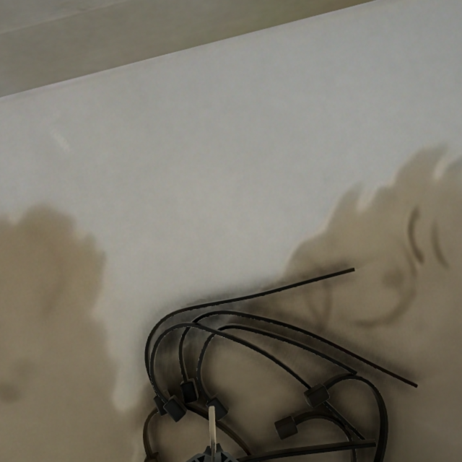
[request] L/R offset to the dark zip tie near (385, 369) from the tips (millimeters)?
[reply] 86 millimeters right.
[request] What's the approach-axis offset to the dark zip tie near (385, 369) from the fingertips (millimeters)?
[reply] 45 millimeters.
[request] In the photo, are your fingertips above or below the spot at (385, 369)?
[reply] Below.
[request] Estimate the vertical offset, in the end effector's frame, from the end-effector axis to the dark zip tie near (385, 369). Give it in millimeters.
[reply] 7 millimeters up.
